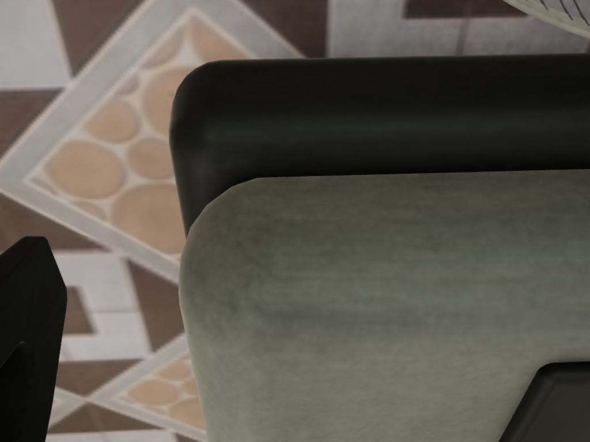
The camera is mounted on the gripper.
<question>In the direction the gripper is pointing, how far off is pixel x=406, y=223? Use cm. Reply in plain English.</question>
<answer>The gripper's remaining advance to be level with pixel x=406, y=223 is 10.3 cm.</answer>
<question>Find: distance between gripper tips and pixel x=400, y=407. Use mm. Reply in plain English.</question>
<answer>Pixel x=400, y=407 lies roughly 182 mm from the fingertips.</answer>
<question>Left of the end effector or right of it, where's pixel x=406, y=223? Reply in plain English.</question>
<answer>Compared with the jaws, pixel x=406, y=223 is off to the right.</answer>
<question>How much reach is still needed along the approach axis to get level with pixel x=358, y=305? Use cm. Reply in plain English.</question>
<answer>To be level with pixel x=358, y=305, the gripper must still advance 7.5 cm.</answer>
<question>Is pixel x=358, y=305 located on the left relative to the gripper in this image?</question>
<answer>No.</answer>
